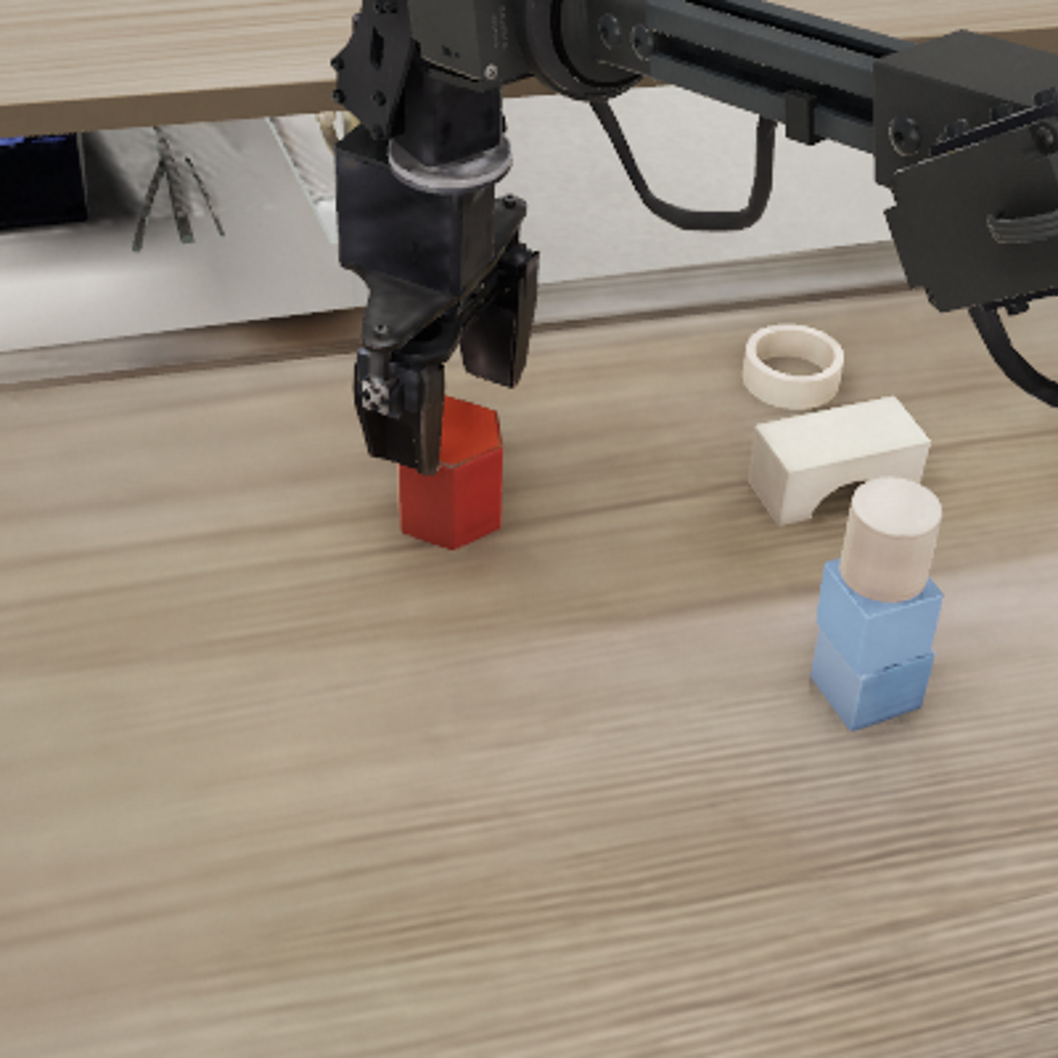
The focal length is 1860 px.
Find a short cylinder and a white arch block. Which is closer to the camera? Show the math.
Short cylinder: at (884, 511), depth ≈ 58.5 cm
White arch block: at (842, 450), depth ≈ 69.7 cm
Comparison: 58.5 < 69.7
Closer to the camera: short cylinder
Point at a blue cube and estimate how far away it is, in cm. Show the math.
Position in the image: (860, 638)
Endpoints: (817, 610), (936, 634)
Apparent size = √((936 - 817)² + (634 - 610)²) = 121 px
True size ≈ 4.0 cm
Depth = focal length · true size / apparent size = 1860 · 4.0 / 121 = 61.5 cm
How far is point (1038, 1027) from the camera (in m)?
0.544
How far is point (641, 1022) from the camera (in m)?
0.536
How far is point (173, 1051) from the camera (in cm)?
51.7
